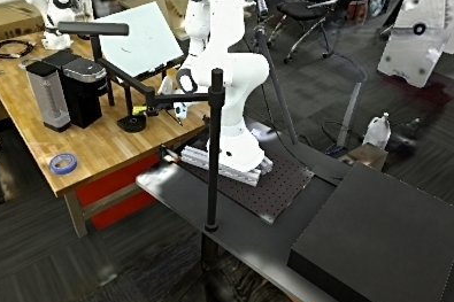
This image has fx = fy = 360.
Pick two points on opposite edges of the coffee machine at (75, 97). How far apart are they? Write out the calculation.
Real size ≈ 32.6 cm
Opposite edges: (74, 53), (76, 125)
Size in the image = sqrt((76 - 74)^2 + (125 - 53)^2) = 72 px
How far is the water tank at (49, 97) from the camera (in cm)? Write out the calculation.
Real size ≈ 12.5 cm
Opposite edges: (36, 101), (63, 94)
Size in the image = sqrt((63 - 36)^2 + (101 - 94)^2) = 28 px
Depth = focal length * real size / size in the image = 360 * 12.5 / 28 = 160.7 cm
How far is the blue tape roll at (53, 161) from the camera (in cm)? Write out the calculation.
Real size ≈ 10.9 cm
Opposite edges: (49, 163), (76, 163)
Size in the image = 76 - 49 = 27 px
Depth = focal length * real size / size in the image = 360 * 10.9 / 27 = 145.3 cm
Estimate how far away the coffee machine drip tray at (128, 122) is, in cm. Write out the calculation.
Real size ≈ 13.6 cm
Opposite edges: (117, 123), (147, 123)
Size in the image = 147 - 117 = 30 px
Depth = focal length * real size / size in the image = 360 * 13.6 / 30 = 163.2 cm
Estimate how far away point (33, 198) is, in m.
2.30
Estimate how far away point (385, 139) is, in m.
2.57
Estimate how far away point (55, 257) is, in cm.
196.8
